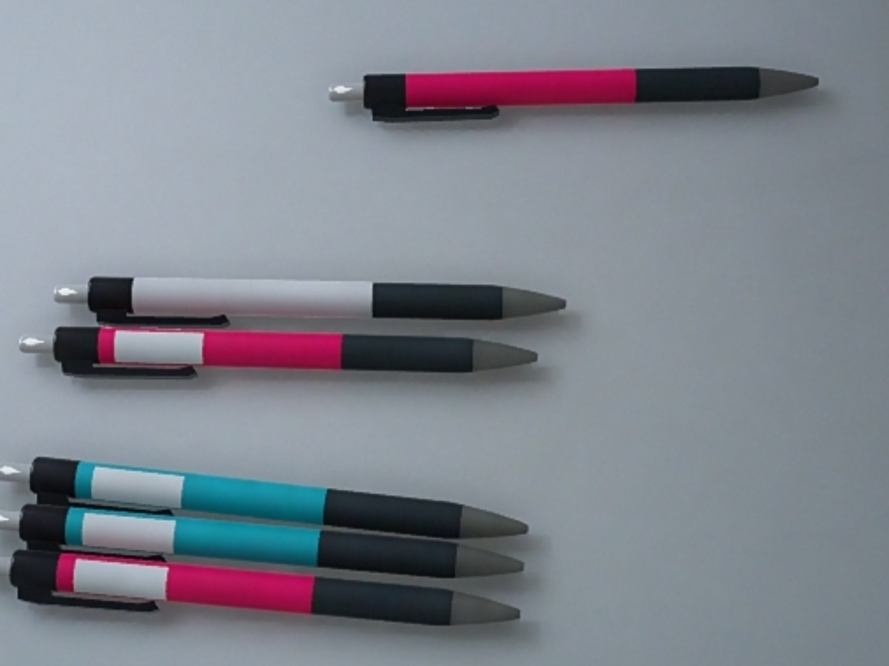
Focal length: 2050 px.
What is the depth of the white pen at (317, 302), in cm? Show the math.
Physical size ≈ 14.1 cm
Endpoints: (58, 302), (565, 302)
Size in pixels = 565 - 58 = 507 px
Distance from the camera = focal length × physical size / size in pixels = 2050 × 14.1 / 507 = 57.0 cm
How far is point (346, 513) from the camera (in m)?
0.533
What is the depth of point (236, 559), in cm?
53.3
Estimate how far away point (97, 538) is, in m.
0.533
